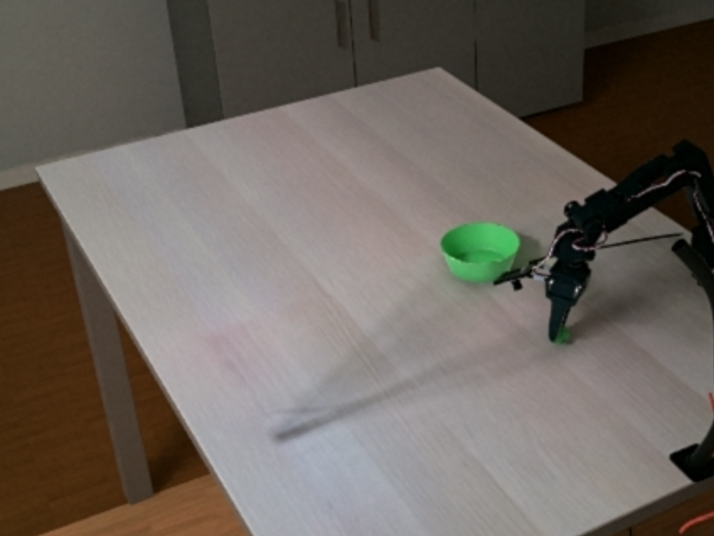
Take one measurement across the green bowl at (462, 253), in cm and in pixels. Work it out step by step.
Actual span ≈ 10.6 cm
Opposite edges: (442, 252), (515, 252)
Apparent span = 515 - 442 = 73 px
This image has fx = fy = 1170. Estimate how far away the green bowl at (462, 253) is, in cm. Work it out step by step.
Distance = focal length × actual span / apparent span = 1170 × 10.6 / 73 = 169.9 cm
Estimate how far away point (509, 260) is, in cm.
165.2
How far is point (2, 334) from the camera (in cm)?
285.0
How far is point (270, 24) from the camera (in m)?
3.17
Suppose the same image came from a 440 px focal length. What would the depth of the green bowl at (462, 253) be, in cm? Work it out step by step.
Distance = focal length × actual span / apparent span = 440 × 10.6 / 73 = 63.9 cm
